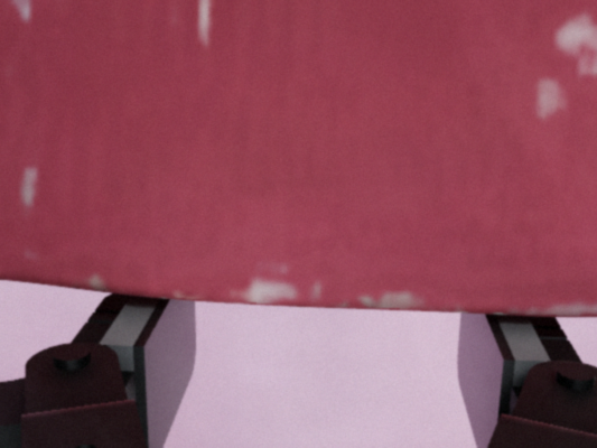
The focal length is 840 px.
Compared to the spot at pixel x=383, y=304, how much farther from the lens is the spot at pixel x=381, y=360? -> 15.5 centimeters
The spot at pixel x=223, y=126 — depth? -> 12.5 centimeters
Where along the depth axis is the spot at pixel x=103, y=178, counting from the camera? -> 12.7 centimeters
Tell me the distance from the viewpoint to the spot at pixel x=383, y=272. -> 12.6 centimeters
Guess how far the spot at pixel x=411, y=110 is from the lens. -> 12.4 centimeters
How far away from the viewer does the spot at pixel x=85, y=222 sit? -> 12.8 centimeters
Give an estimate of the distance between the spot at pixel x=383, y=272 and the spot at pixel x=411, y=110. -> 2.4 centimeters
